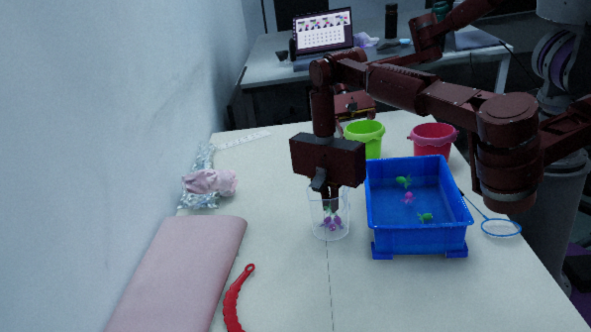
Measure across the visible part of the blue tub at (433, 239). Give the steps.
Actual size ~ 19.7 cm
Opposite edges: (366, 211), (466, 204)
Size in pixels = sqrt((466 - 366)**2 + (211 - 204)**2) = 100 px
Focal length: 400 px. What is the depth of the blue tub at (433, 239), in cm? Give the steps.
Distance = focal length * actual size / size in pixels = 400 * 19.7 / 100 = 78.8 cm
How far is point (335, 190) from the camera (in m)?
0.878
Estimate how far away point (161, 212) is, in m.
1.033
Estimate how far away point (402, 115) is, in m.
1.442
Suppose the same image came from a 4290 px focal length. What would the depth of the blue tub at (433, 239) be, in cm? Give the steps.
Distance = focal length * actual size / size in pixels = 4290 * 19.7 / 100 = 845.1 cm
